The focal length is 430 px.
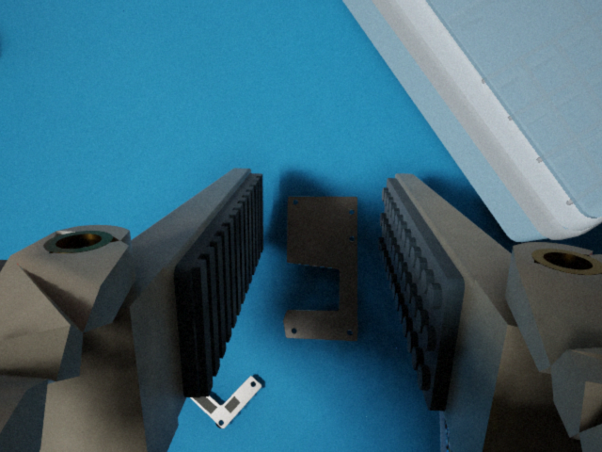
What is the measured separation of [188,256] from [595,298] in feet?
0.140

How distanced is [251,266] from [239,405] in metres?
0.044

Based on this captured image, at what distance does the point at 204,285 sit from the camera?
54mm

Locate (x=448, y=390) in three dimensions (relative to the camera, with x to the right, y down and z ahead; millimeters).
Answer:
(18, 21, 54)

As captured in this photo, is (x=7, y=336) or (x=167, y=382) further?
(x=167, y=382)

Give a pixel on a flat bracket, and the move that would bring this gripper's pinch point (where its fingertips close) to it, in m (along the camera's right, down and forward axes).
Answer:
[314,242], offset (-0.001, 0.007, 0.015)

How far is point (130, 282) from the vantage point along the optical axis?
42 mm

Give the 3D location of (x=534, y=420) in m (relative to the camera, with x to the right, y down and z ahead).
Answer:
(0.022, 0.018, 0.040)

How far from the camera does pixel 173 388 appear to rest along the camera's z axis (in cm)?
5.3

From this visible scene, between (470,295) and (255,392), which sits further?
(255,392)

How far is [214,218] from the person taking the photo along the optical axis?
0.069 metres

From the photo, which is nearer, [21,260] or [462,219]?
[21,260]

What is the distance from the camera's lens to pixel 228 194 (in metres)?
0.080

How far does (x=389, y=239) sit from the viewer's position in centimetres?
8.7

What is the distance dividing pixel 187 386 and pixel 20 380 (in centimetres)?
3.4

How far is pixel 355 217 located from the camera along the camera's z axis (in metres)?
0.119

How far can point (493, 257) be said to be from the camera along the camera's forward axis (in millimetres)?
54

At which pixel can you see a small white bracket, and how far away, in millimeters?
(246, 394), 113 millimeters

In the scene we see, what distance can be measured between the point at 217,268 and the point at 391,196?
4.6 cm
